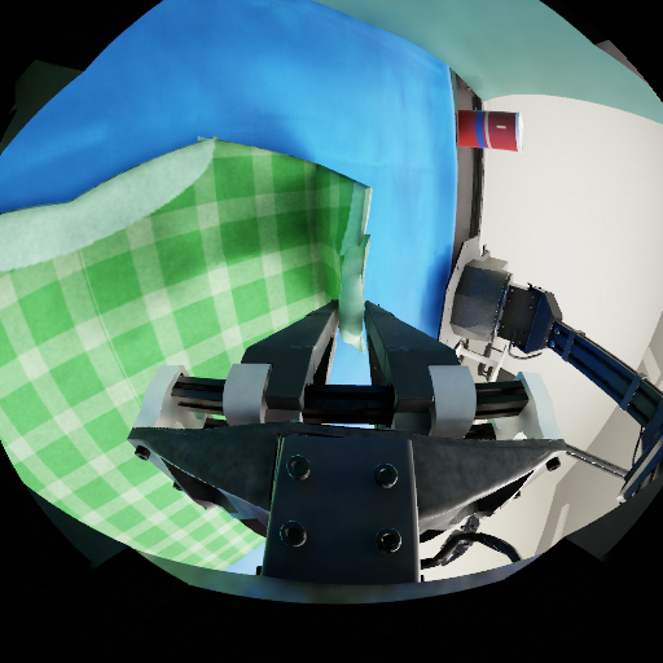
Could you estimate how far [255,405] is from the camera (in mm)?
76

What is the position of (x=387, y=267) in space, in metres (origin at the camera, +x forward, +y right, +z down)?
(0.297, 0.062, -0.071)

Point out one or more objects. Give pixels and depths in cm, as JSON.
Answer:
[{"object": "can", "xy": [478, 124], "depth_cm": 28.3}]

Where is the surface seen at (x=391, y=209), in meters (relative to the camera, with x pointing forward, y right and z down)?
(0.268, 0.063, -0.129)

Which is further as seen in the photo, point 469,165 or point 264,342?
point 469,165

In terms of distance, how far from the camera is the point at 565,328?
0.919 ft

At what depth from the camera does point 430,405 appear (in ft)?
0.243

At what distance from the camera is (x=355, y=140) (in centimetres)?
19.9

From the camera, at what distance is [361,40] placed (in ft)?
0.503

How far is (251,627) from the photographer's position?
0.98 inches

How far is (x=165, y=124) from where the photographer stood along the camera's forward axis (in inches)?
3.89

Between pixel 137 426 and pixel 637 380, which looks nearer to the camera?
pixel 137 426

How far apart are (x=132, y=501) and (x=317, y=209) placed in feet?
0.848

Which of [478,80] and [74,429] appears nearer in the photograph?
[74,429]

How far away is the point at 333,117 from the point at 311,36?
76mm

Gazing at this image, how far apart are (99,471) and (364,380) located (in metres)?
0.295

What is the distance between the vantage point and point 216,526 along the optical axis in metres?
0.217

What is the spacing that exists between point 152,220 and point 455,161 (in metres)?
0.371
